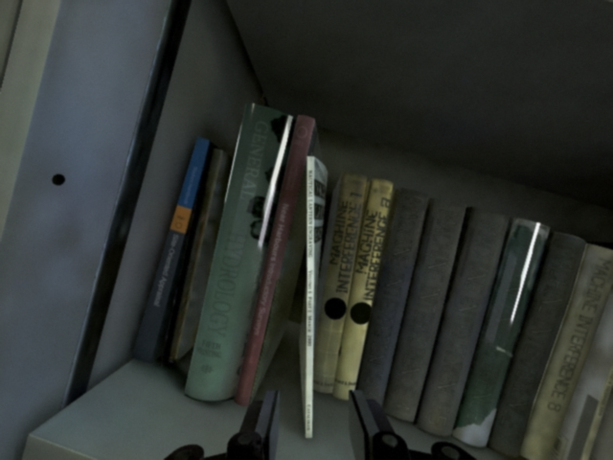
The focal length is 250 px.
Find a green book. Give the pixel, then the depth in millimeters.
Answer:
(256, 148), 214 millimeters

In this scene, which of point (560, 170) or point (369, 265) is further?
point (560, 170)

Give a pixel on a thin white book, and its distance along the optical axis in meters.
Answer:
(315, 197), 0.214 meters

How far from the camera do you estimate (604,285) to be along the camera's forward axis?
10.67 inches

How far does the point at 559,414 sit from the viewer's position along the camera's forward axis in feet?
0.910

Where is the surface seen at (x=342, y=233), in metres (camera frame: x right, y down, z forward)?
(0.040, 0.004, 0.278)

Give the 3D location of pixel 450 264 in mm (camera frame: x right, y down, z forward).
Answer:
(160, 38, 276)

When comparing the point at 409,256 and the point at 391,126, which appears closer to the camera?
the point at 409,256

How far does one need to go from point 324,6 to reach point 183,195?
0.672 feet

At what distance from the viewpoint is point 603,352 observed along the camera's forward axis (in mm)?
266

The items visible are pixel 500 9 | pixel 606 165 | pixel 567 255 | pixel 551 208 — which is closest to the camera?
pixel 500 9

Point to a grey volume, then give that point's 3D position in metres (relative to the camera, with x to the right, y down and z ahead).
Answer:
[537,327], at (0.252, 0.106, 0.271)

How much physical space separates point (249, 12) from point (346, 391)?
405mm

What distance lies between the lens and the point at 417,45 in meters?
0.214

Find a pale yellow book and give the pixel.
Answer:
(356,312)

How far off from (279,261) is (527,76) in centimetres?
26.7

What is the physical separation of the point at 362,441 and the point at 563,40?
0.909ft

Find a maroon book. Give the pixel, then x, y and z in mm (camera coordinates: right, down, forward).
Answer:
(289,234), at (-16, 4, 240)

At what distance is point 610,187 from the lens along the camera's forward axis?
35.1 cm

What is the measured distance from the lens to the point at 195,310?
0.279m

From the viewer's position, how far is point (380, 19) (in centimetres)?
20.1

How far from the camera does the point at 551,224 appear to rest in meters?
0.432
